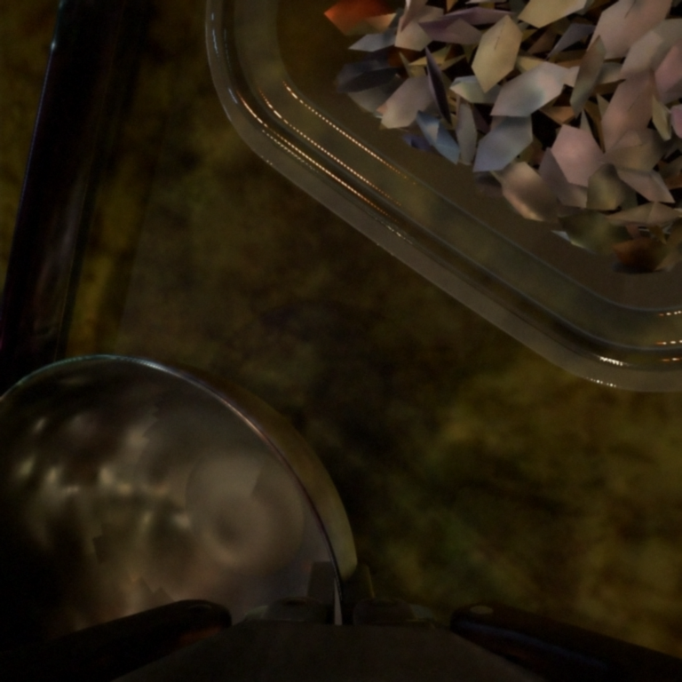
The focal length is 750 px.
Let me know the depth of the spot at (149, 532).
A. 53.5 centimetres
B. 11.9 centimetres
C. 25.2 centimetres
C.
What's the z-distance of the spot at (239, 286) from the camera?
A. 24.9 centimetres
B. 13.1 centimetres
A.
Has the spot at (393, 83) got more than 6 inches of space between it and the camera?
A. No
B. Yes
B.
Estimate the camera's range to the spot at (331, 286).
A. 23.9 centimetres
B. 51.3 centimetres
A.
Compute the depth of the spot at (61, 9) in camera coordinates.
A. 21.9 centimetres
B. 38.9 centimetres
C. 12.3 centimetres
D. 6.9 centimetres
A.
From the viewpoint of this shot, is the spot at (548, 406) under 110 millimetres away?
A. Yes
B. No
B.
